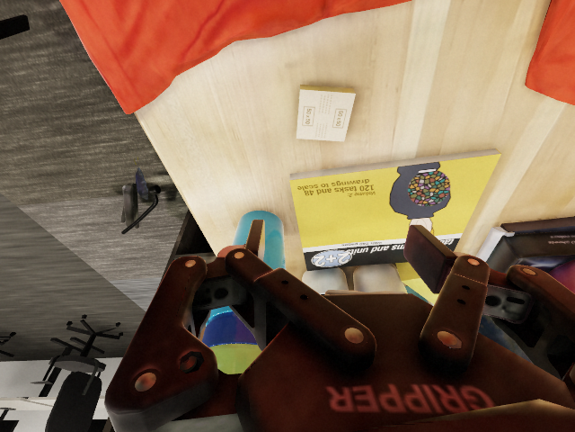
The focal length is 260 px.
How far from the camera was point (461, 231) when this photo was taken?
1.189 feet

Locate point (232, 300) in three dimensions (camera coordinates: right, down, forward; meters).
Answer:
(-0.023, 0.035, 0.109)

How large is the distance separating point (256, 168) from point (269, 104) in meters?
0.077

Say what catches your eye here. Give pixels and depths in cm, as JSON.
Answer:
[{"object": "yellow book", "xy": [357, 226], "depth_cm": 35.7}]

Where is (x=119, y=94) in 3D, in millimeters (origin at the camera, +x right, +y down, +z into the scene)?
(-159, -115, 245)

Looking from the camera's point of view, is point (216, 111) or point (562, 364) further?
point (216, 111)

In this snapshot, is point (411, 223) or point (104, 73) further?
point (411, 223)

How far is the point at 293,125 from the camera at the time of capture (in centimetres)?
26.7

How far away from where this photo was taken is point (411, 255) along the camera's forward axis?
150 mm

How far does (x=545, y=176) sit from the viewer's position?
1.010 ft

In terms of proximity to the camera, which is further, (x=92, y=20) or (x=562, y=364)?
(x=92, y=20)

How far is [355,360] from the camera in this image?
0.205ft

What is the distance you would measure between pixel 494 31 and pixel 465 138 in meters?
0.095

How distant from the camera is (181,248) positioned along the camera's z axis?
5.124 ft

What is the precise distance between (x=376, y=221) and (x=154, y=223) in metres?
1.894

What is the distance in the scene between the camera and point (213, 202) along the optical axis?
344 mm

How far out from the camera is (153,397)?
5.5 centimetres

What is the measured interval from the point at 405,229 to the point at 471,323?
0.308m
